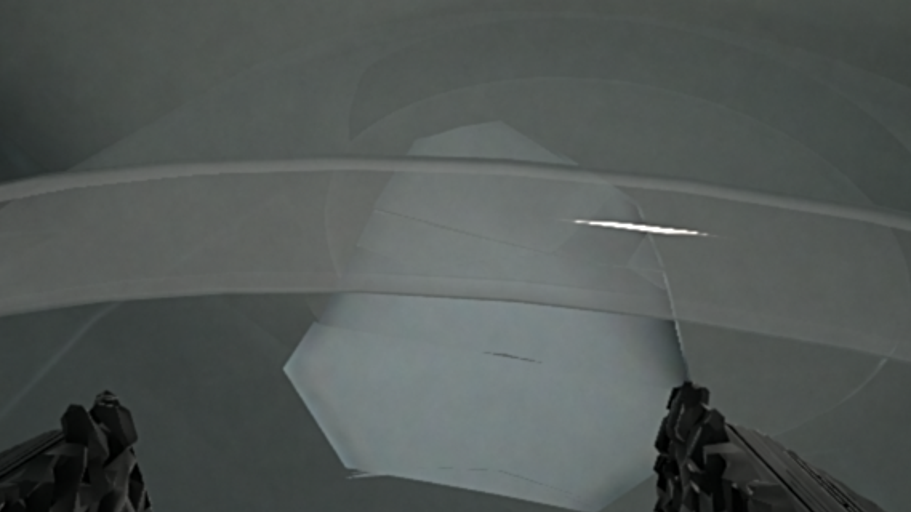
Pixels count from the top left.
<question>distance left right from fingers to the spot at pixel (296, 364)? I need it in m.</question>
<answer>left 0.011 metres</answer>
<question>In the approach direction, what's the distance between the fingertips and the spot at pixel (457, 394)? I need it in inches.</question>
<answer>0.7 inches</answer>
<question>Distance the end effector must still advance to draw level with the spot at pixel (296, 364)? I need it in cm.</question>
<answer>1.6 centimetres</answer>
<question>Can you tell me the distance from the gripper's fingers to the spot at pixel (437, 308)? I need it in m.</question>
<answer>0.020 metres</answer>
